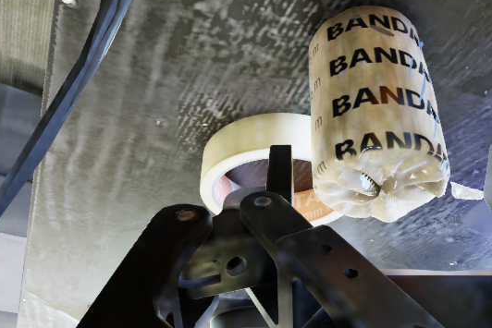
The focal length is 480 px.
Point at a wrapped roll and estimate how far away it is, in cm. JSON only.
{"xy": [360, 85], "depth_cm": 17.4}
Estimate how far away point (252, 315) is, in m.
0.51
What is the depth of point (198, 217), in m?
0.11
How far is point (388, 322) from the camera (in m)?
0.08
